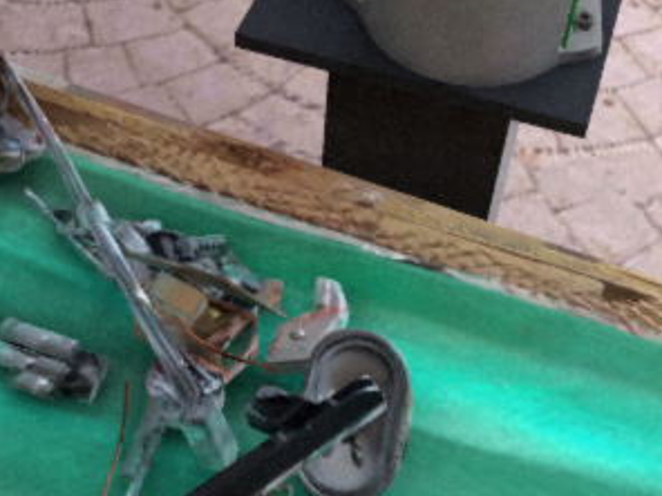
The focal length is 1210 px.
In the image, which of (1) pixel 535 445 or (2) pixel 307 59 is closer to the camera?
(1) pixel 535 445

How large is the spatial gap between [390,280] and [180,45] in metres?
1.381

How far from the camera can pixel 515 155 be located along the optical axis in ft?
6.210

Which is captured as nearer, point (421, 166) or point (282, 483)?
point (282, 483)

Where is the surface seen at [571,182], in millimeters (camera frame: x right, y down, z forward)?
(373, -102, 1862)

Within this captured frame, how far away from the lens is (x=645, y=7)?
7.120 ft

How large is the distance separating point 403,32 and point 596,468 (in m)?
0.314

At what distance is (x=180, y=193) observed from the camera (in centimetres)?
73.2

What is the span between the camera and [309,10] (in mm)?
824

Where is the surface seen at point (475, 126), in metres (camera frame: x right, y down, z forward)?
(0.104, -0.088, 0.864)

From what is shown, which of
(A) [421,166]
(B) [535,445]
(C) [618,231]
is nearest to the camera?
(B) [535,445]

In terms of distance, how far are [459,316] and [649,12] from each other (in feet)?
5.354

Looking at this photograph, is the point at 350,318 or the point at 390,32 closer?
the point at 350,318

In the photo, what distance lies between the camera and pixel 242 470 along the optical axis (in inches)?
20.90

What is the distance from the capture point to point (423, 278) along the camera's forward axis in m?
0.697

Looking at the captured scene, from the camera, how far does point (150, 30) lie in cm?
202.0

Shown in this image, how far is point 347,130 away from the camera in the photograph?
2.977 feet

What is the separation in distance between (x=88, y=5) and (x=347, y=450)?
160.7 centimetres

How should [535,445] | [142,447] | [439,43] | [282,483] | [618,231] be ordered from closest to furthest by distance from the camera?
1. [282,483]
2. [142,447]
3. [535,445]
4. [439,43]
5. [618,231]

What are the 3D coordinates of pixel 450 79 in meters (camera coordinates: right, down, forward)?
(0.078, -0.110, 0.782)

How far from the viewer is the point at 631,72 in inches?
80.59

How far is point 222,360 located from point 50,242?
151 millimetres

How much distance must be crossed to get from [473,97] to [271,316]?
21.0 cm
